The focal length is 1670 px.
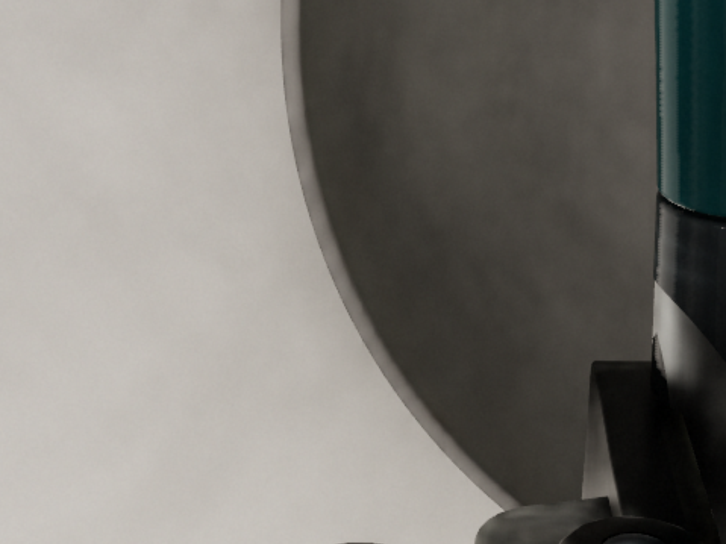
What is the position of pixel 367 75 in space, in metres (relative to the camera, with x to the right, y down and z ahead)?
(0.001, -0.028, 0.234)

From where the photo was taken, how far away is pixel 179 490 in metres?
0.298

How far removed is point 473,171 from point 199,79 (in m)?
0.050

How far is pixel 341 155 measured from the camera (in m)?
0.220

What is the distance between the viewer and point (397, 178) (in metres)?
0.239

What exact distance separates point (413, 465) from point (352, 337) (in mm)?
26

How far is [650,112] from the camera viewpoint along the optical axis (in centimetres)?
26.7

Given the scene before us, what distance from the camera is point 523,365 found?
24.7cm

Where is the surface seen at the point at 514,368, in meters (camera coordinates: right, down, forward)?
(0.022, 0.014, 0.245)

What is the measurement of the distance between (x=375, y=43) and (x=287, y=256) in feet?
0.188

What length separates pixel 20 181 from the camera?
11.01 inches

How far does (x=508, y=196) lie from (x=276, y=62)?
0.045 metres

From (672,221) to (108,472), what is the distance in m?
0.171

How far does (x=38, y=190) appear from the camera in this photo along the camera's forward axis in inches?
11.03

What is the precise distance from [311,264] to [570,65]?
56 mm

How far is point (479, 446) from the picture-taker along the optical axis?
0.730 ft

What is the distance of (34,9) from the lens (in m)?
0.270

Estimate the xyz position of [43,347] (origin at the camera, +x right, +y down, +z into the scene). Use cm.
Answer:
(-5.5, 1.3, 29.0)
